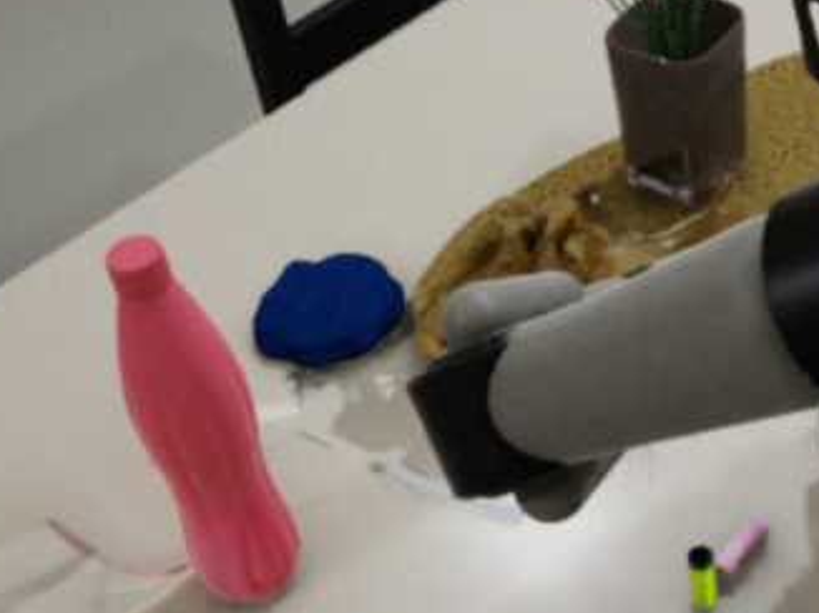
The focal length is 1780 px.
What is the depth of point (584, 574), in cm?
124.9
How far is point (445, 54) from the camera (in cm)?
172.1
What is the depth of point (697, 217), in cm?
150.8
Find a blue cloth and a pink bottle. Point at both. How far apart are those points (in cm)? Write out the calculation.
Blue cloth: at (297, 315), depth ≈ 142.6 cm
Pink bottle: at (169, 380), depth ≈ 110.4 cm
Gap across the image ≈ 5.9 cm
Depth gap = 142.6 − 110.4 = 32.2 cm
Straight-line distance = √(gap across the image² + depth gap²) = √(5.9² + 32.2²) = 32.7 cm
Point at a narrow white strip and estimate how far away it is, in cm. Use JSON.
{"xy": [501, 508], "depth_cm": 129.7}
